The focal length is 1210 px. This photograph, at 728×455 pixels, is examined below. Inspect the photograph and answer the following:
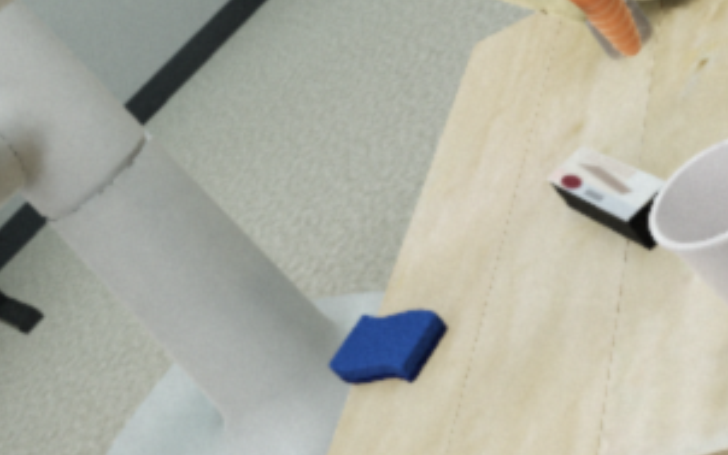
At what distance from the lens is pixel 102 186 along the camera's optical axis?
4.551ft

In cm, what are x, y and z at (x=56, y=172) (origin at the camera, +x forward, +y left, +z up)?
(136.9, 33.8, 6.2)

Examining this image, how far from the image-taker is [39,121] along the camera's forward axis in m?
1.347

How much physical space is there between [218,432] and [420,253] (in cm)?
51.4

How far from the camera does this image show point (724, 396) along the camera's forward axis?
32.10 inches

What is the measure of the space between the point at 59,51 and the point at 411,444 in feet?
2.099

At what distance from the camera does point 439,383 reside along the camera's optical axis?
3.478 ft

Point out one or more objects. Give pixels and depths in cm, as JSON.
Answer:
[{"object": "orange carrot", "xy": [620, 30], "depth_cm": 88.6}, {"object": "blue sponge", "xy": [406, 335], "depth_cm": 111.2}, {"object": "plastic cup", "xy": [717, 227], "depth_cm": 81.5}]

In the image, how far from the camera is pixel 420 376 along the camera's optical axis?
1.089 meters

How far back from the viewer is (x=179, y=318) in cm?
145.2

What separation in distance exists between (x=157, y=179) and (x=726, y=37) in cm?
65.9

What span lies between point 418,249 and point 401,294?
68mm

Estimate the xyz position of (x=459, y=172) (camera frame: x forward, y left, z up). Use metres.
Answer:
(1.339, -0.106, 0.062)

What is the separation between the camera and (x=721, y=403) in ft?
2.664

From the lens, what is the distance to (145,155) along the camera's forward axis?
1.413 meters
